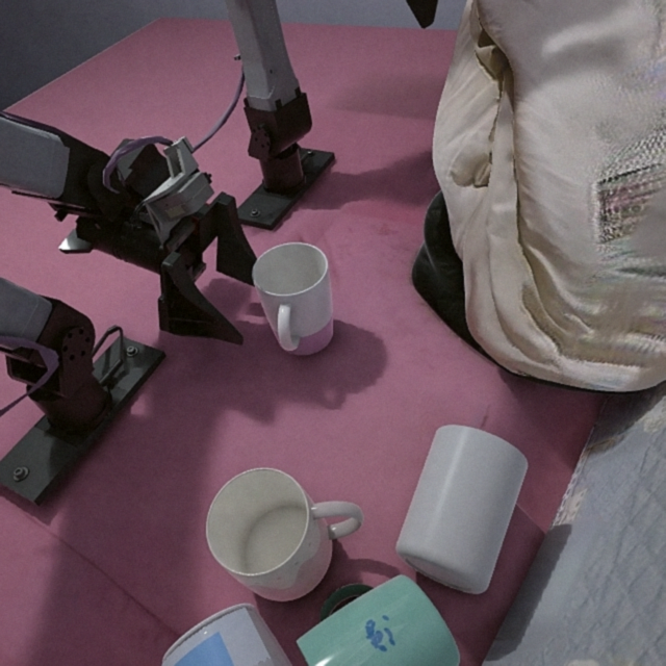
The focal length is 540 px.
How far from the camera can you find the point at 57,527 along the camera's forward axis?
54.6 centimetres

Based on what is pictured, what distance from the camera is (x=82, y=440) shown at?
1.902 feet

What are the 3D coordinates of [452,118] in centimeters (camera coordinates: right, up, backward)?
(13.2, 23.8, -59.6)

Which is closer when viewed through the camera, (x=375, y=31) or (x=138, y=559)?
(x=138, y=559)

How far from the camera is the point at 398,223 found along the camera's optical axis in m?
0.772

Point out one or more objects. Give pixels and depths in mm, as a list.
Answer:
- plain white cup [471,485]: 422 mm
- white mug [248,522]: 491 mm

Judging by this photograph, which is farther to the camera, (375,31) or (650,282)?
(375,31)

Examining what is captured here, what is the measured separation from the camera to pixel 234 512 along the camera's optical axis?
1.524 feet

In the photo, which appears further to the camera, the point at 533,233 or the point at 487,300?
the point at 487,300

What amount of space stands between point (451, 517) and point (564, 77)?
1.241ft

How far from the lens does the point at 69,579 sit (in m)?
0.514

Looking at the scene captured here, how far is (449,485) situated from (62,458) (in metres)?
0.401

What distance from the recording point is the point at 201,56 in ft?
4.312

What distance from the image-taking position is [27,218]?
915 mm

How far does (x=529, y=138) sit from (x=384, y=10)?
43.24 inches

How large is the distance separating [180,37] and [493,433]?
136.9 centimetres

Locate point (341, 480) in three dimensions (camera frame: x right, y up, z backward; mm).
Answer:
(9, -143, -522)

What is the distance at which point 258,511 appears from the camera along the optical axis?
1.626ft
